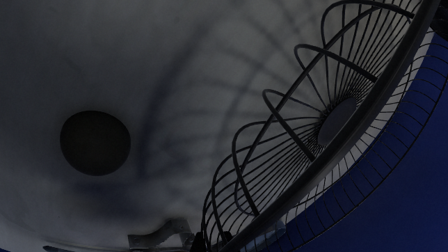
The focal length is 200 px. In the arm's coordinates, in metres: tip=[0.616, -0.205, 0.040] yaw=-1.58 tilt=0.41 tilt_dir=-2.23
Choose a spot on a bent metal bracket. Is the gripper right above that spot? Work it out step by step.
Bent metal bracket: at (150, 241)
Going straight down, the gripper lands at: (188, 175)
Gap right in the picture ≈ -0.047 m
Gap up in the picture ≈ -0.084 m
Picture right, in the arm's axes = (cos(yaw), sin(yaw)) = (cos(-1.58), sin(-1.58)) = (-0.009, -1.000)
Picture up, in the arm's axes = (-sin(yaw), cos(yaw)) = (1.000, -0.009)
Move = gap right * picture right + gap up * picture up = -0.047 * (-0.009, -1.000) + (-0.084) * (1.000, -0.009) = (-0.084, 0.048) m
Target = tip + move = (0.616, -0.205) + (-0.084, 0.048) = (0.532, -0.157) m
Length of the move = sqrt((-0.084)^2 + 0.048^2) = 0.097 m
Lined up (within 0.02 m)? 0.097 >= 0.02, so no
